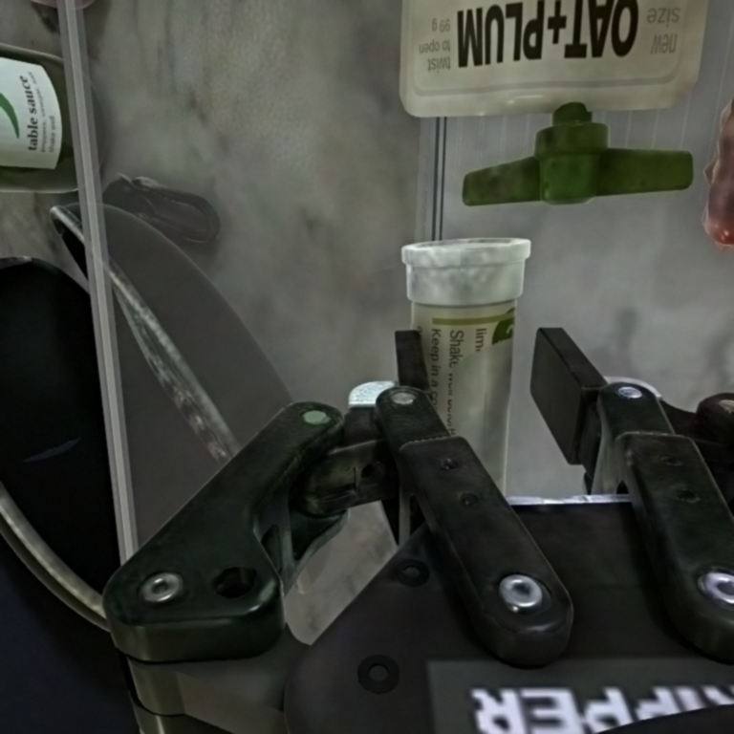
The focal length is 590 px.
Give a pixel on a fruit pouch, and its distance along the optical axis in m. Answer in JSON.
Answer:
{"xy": [525, 75], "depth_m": 0.140}

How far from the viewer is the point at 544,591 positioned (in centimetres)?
7.4

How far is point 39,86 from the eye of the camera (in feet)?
0.672

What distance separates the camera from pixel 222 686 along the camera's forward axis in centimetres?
7.6

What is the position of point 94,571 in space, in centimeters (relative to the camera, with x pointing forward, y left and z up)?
(21.2, 9.7, -7.3)

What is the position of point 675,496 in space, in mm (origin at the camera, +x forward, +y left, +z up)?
(89, -46, -19)

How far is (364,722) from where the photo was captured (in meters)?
0.065

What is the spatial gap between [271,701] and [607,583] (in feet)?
0.156

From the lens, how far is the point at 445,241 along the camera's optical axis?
0.174 metres

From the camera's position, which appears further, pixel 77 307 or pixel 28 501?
pixel 77 307

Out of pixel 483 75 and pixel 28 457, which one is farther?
pixel 28 457

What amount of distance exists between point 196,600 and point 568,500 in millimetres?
61

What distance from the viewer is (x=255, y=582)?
81 millimetres

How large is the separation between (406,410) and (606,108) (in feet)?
0.286

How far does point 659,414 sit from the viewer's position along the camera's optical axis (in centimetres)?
11.7

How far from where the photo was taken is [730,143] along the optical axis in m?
0.130

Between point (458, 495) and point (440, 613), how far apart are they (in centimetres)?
1.8

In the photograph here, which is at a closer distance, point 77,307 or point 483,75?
point 483,75
